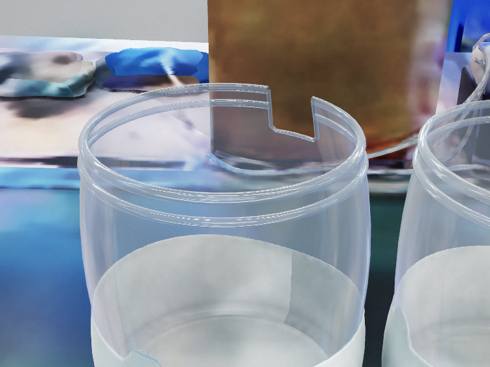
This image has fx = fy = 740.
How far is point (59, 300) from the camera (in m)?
0.559
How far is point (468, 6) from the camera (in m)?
1.645
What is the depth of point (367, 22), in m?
0.713
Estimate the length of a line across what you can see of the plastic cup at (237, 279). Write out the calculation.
Real size ≈ 14.6 cm
Edge pixels: (86, 285), (368, 275)
Size in the image = √((368 − 86)² + (285 − 275)²) = 282 px
